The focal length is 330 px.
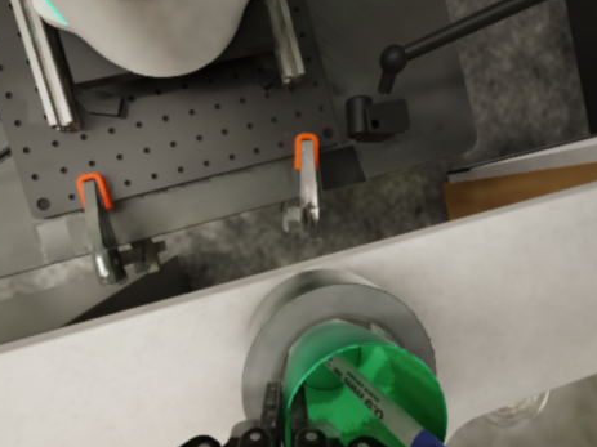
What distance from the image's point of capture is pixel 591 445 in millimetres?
463

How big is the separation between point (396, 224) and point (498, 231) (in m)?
0.93

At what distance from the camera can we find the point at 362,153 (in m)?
0.36

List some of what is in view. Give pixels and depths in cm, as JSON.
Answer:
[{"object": "pen", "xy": [368, 397], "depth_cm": 17.2}]

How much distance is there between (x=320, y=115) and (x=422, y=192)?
942 millimetres

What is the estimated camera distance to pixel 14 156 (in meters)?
0.29

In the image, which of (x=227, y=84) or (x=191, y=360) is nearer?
(x=191, y=360)

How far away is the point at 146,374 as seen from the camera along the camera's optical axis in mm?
221

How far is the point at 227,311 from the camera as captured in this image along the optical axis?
228mm

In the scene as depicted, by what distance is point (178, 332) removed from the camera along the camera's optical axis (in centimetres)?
22.3

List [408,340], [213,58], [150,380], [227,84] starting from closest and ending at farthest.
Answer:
[408,340]
[150,380]
[213,58]
[227,84]

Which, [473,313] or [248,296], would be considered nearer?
[248,296]

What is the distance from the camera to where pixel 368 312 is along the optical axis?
0.629 feet

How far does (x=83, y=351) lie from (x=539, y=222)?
1.141 feet

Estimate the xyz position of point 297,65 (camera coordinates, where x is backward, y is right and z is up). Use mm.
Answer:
(-310, -2, 150)

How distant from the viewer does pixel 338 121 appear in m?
0.35

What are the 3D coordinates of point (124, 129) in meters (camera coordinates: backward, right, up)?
(-0.307, -0.165, 0.089)

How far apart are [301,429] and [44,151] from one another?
323 mm
